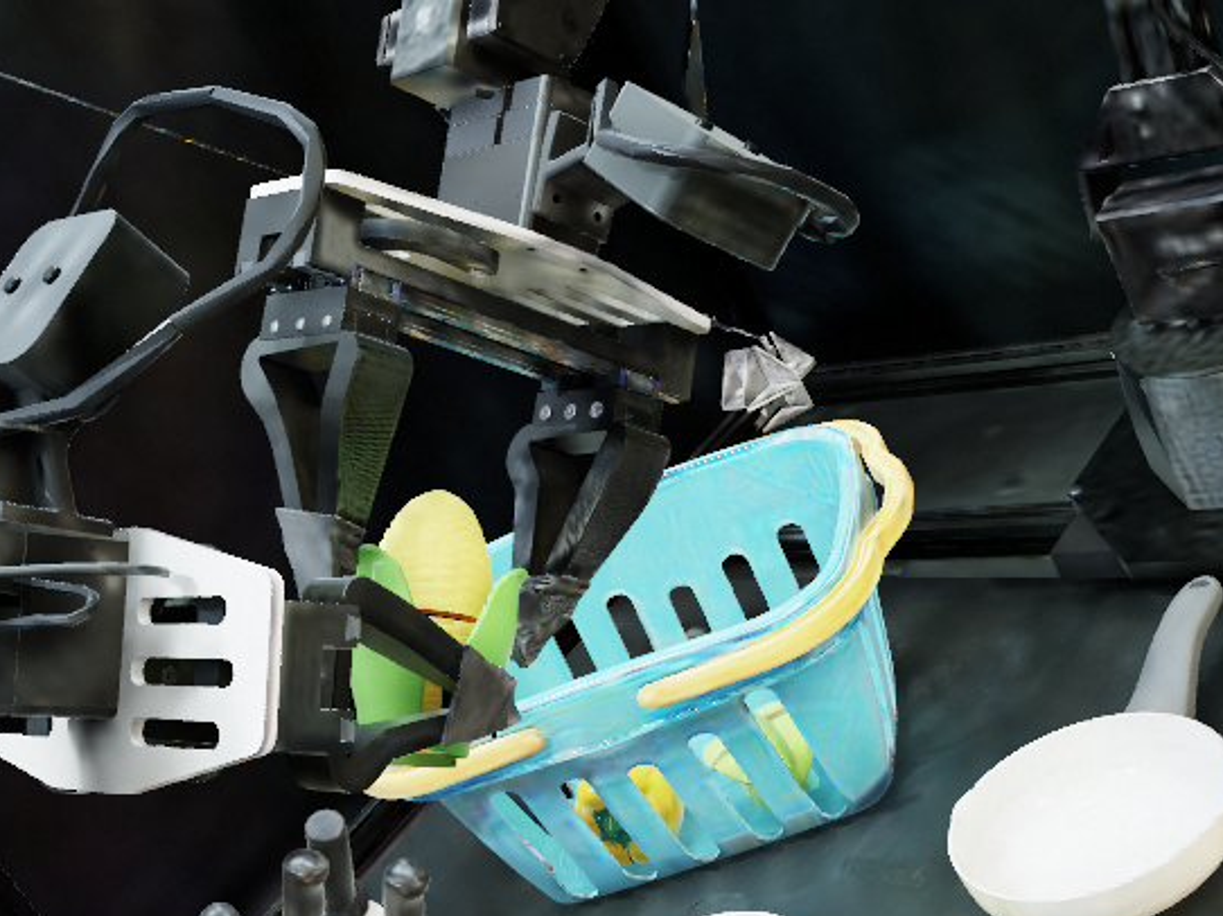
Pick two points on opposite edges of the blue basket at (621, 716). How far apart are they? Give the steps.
Real span ≈ 25.5 cm
Edge pixels: (535, 886), (912, 485)
Span in the image = √((912 - 535)² + (886 - 485)²) = 550 px
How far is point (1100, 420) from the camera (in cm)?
113.2
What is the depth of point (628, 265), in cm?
127.2
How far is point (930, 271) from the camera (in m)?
1.258
